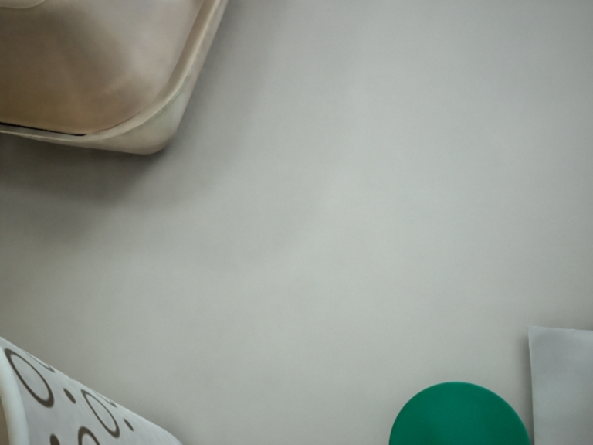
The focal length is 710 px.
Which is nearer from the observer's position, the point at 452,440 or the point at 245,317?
the point at 452,440

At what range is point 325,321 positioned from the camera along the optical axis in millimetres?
224

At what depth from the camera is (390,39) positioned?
0.26m

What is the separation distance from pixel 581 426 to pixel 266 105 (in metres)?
0.15

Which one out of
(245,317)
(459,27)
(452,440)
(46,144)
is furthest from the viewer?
(46,144)

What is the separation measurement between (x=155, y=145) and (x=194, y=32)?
0.05 meters

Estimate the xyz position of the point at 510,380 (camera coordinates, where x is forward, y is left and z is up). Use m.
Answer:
(0.204, -0.061, -0.045)

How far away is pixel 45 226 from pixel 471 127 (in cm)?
15.6

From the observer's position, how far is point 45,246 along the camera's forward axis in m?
0.26

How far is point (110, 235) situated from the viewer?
25.5 cm

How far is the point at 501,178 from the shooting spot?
227 mm

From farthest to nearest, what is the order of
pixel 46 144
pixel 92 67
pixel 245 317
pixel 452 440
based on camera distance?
pixel 46 144, pixel 245 317, pixel 92 67, pixel 452 440

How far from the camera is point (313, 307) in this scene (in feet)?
0.74

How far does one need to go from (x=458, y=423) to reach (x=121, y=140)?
0.14 metres

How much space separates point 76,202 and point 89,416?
5.12 inches

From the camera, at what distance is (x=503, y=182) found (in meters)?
0.23

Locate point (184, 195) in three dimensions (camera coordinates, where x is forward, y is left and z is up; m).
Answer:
(0.253, 0.040, 0.010)

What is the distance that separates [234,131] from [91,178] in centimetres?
5.7

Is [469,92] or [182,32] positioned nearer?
[182,32]

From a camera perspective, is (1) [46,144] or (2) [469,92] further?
(1) [46,144]

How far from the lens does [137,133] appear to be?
225mm

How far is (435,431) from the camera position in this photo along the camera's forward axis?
146 mm

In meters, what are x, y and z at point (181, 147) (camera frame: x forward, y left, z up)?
(0.261, 0.042, 0.027)
